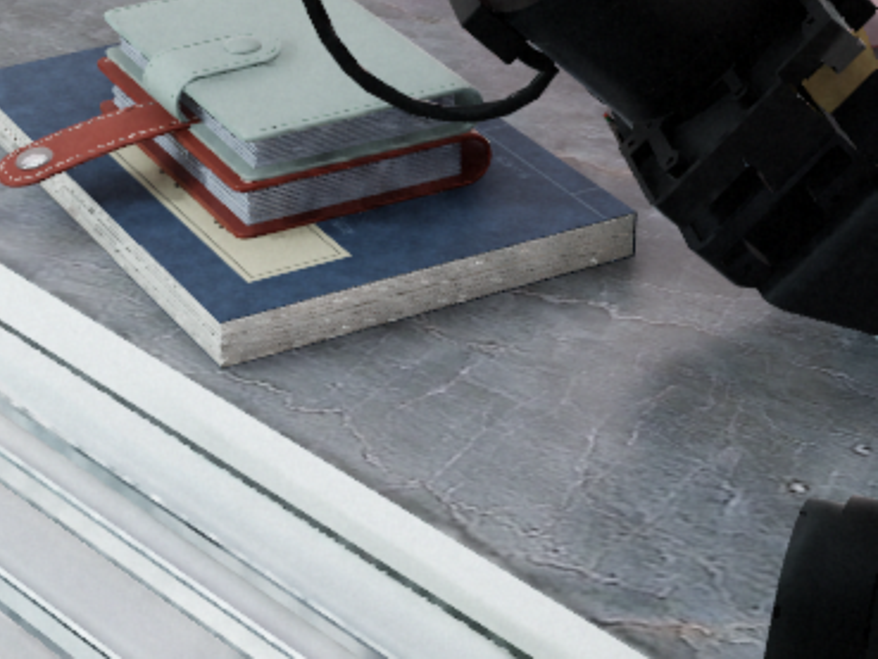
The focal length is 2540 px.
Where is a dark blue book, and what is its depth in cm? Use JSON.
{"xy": [374, 281], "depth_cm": 66.7}
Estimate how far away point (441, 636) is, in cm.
58.7
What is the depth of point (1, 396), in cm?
68.9
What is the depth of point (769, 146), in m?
0.58
